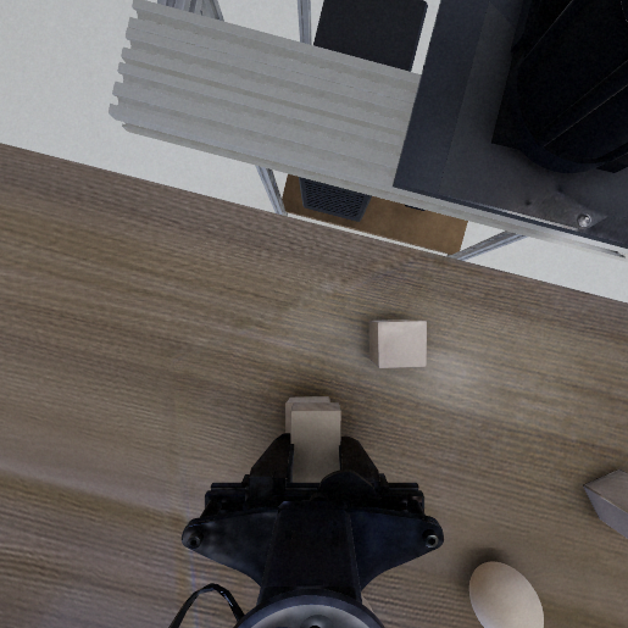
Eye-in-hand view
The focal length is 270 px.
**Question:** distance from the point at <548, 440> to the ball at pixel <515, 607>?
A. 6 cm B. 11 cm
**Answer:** B.

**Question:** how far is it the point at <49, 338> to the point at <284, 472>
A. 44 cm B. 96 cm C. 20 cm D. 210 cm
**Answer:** C.

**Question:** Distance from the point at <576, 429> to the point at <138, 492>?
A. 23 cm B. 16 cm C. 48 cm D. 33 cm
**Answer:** D.

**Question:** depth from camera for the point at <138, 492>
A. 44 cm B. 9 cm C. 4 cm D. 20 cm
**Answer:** D.

